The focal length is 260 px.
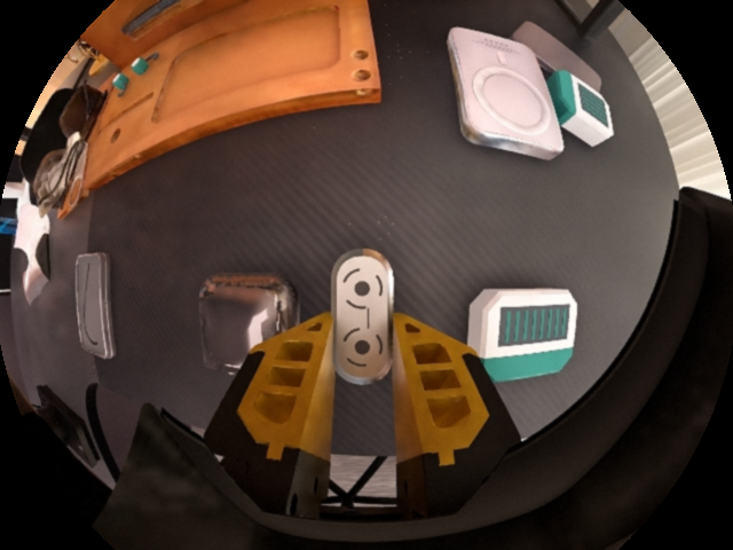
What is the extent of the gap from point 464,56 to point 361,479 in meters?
1.115

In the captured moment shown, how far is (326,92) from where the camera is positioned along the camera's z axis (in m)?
0.113

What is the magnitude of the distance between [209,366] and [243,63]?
193 millimetres

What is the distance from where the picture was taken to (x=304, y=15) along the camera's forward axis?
119 mm

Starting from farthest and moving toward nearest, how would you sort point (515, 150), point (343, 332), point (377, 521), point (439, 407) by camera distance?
point (515, 150)
point (343, 332)
point (439, 407)
point (377, 521)

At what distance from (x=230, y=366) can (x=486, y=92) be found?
199 millimetres

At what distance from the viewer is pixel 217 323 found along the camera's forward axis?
106 mm

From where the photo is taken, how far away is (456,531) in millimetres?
19

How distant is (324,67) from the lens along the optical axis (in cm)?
11.8

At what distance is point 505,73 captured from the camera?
10.9cm

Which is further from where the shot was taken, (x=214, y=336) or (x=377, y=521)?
(x=214, y=336)

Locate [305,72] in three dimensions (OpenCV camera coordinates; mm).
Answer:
(-35, -117, 114)

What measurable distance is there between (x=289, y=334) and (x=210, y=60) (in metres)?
0.211

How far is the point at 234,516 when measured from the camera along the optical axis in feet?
0.049

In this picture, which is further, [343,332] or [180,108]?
[180,108]

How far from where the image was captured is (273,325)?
4.15 inches

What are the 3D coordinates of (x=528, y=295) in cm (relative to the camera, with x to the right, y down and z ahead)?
(7.4, 0.9, 10.2)
